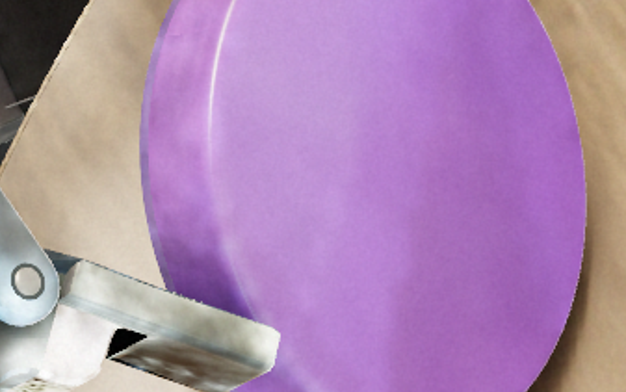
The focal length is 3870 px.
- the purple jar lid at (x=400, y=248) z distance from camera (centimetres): 64.3
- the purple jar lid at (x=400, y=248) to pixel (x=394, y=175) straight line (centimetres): 1.2
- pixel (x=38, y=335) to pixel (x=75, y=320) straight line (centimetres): 0.7
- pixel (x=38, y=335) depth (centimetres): 59.5
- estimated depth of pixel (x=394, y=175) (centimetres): 64.4
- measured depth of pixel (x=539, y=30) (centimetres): 67.6
